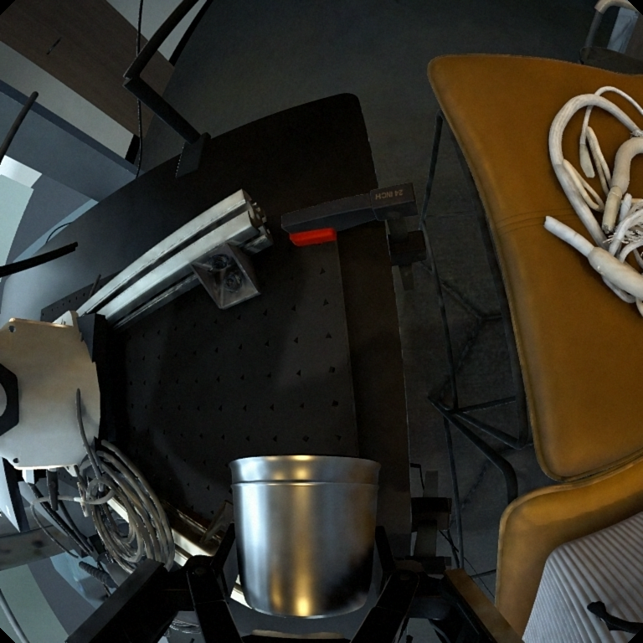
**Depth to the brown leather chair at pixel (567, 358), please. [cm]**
I'd say 19 centimetres.

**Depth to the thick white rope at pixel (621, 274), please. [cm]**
I'd say 16 centimetres.

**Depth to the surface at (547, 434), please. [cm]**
I'd say 18 centimetres.

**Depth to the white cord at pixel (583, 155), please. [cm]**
I'd say 20 centimetres.

